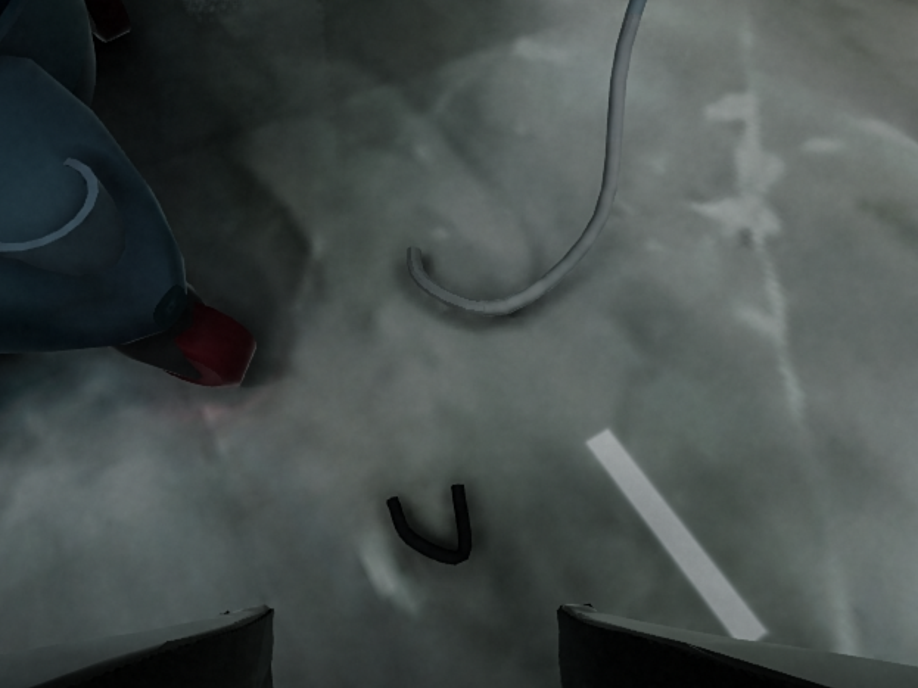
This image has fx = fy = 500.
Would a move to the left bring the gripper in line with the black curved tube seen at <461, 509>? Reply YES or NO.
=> NO
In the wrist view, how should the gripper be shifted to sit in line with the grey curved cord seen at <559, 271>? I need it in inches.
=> Right by 2.4 in; up by 3.2 in
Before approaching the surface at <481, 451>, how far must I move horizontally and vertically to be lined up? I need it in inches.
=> Right by 1.1 in; up by 0.4 in
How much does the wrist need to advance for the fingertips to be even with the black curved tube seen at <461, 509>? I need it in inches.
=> About 3.9 in
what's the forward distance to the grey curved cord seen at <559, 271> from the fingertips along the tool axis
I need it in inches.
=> About 4.8 in
